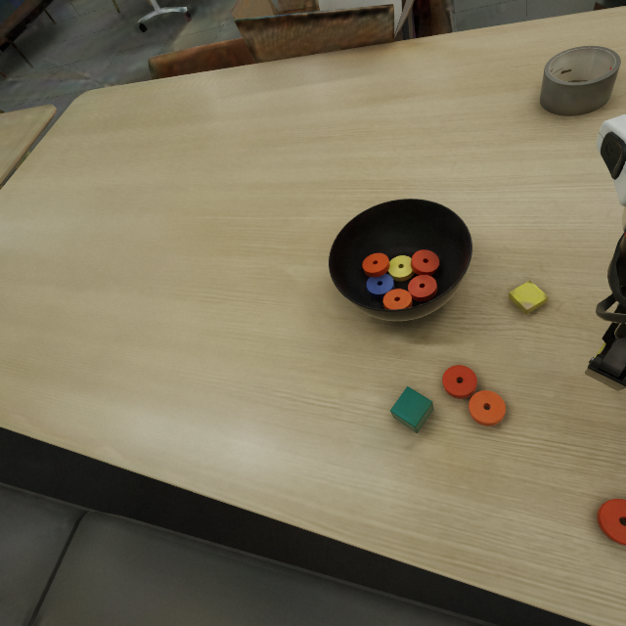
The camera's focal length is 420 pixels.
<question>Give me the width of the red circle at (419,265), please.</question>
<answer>around 36 millimeters</answer>
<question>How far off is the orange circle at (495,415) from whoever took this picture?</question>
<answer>around 433 millimeters</answer>
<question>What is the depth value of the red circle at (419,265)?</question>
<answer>around 542 millimeters</answer>
